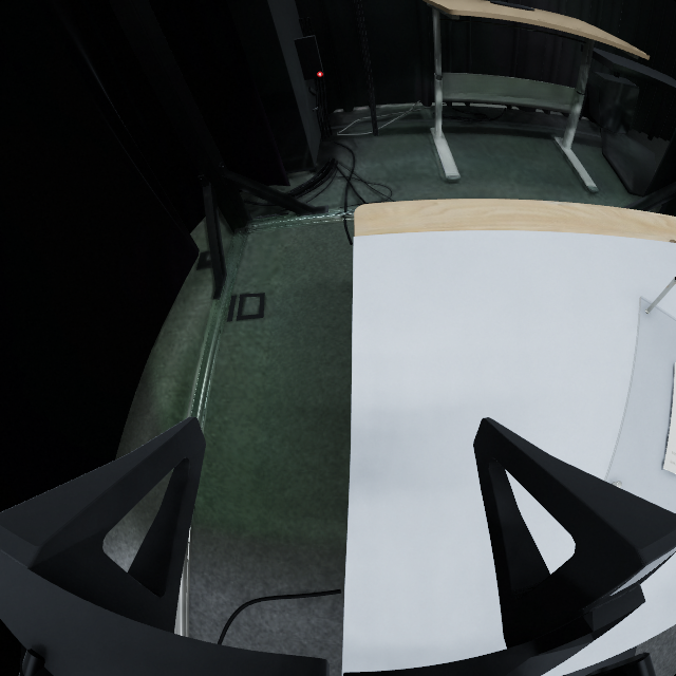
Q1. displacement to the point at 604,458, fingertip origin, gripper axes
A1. Right: 0.253 m / down: 0.128 m / forward: 0.064 m.

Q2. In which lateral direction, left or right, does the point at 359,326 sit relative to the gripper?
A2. Right.

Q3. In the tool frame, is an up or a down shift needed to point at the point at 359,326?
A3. Down.

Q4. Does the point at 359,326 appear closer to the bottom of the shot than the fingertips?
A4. No.

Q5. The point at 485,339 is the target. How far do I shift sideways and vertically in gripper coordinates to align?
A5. Right: 0.145 m / down: 0.067 m.

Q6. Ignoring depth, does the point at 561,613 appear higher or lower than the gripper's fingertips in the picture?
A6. Lower.

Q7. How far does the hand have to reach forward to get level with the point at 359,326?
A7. 0.220 m.

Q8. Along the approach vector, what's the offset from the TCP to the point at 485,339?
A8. 0.188 m.

